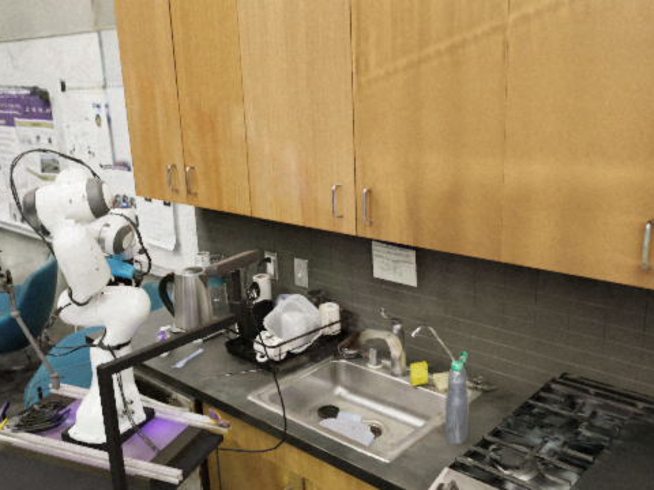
From the camera's point of view, which is nearer: the cabinet door seen at (214, 27) or the spot at (173, 340)? Answer: spot at (173, 340)
Order the spot at (244, 21) and the silver electric kettle seen at (195, 306) by distance to the camera: which is closest? Answer: spot at (244, 21)
How far away does the clear plastic container seen at (299, 316) sit from the point where this was shot (m)? Digits only. Answer: 2.33
So how far is the spot at (165, 398) from the clear plastic container seen at (299, 316) (m)? Digits only. Answer: 0.54
What's the camera depth reading for the spot at (497, 202) (m)? Digits only. Answer: 1.69
Camera-to-spot at (574, 247) range (m)? Digits only. Answer: 1.59
